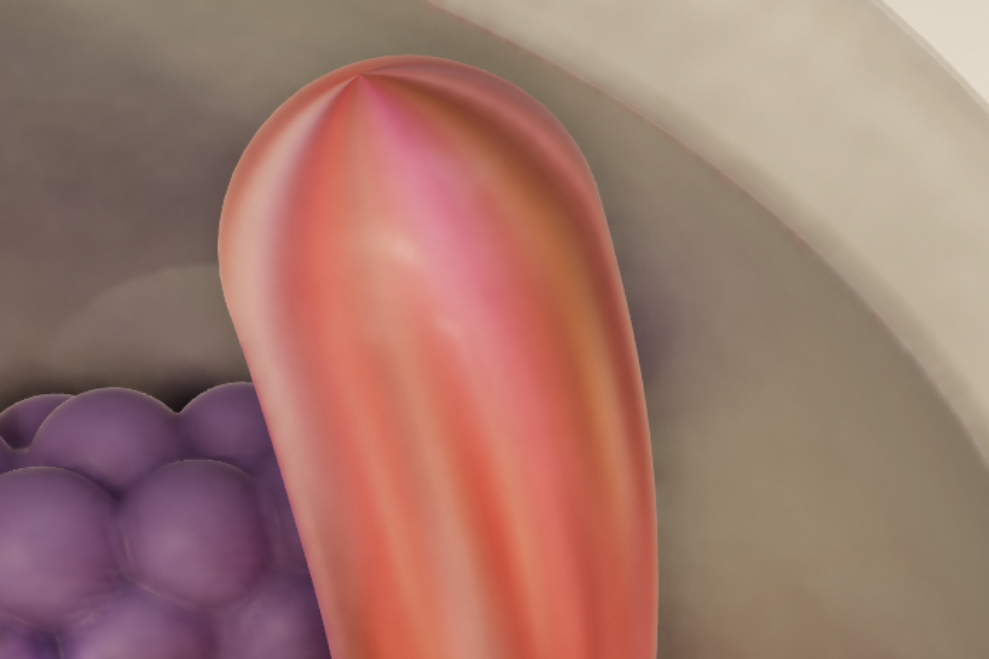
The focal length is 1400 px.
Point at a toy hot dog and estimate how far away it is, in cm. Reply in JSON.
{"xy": [446, 180], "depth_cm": 8.0}
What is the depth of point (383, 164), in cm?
8.0
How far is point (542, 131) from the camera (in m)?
0.086
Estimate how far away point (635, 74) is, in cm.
6.7
